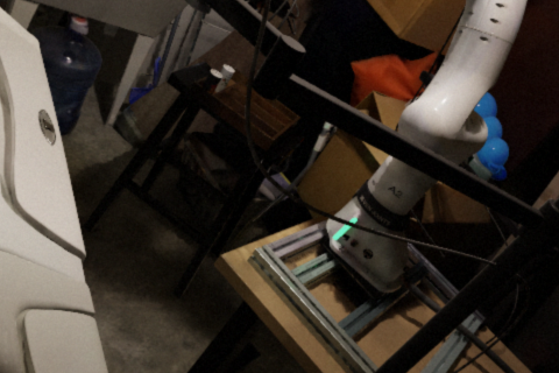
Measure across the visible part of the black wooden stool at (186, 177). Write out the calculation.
Real size ≈ 47.6 cm
Edge pixels: (138, 149), (245, 211)
Size in the image = √((245 − 138)² + (211 − 149)²) = 124 px
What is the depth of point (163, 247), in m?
2.17
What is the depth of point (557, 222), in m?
0.69
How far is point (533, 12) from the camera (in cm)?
209.2
